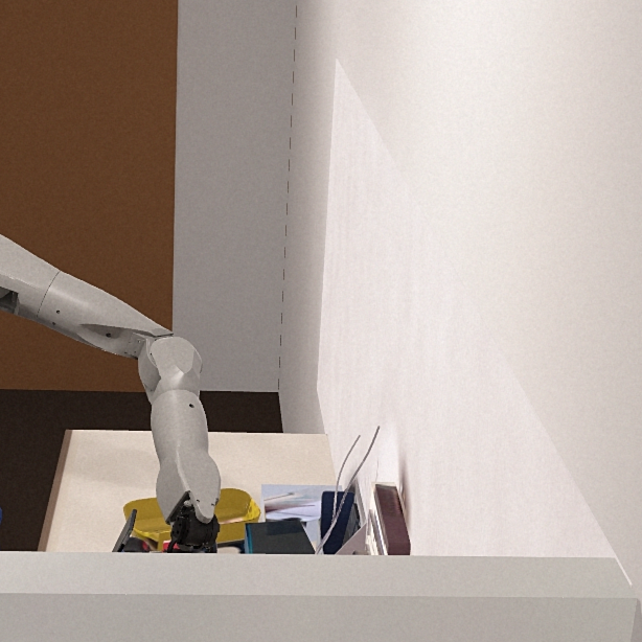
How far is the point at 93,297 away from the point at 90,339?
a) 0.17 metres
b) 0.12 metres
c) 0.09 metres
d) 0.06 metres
c
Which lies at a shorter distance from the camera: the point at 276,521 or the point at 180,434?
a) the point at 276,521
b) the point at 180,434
b
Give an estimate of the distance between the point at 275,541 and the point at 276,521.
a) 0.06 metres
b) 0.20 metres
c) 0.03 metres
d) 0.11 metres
d
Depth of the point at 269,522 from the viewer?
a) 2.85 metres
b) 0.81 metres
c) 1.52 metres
a
